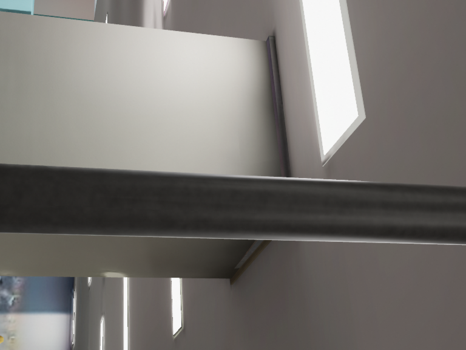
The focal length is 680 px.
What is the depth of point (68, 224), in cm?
17.5
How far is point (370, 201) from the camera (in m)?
0.19
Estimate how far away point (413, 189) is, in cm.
20.0
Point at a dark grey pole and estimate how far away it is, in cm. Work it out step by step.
Location: (133, 208)
Endpoints: (237, 239), (239, 175)
Apparent size = √((239 − 237)² + (239 − 175)²) = 64 px
Real size ≈ 1.8 cm
Distance = focal length × real size ÷ apparent size = 680 × 1.8 ÷ 64 = 19.1 cm
